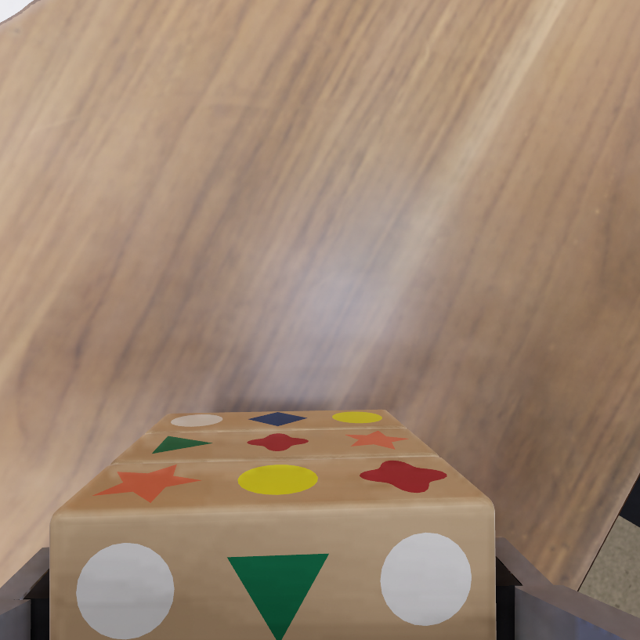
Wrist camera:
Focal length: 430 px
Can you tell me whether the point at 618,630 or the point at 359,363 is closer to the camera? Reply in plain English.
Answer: The point at 618,630 is nearer.
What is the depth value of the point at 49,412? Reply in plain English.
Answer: 145 mm, roughly.
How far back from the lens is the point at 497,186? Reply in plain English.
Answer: The point at 497,186 sits about 159 mm away.
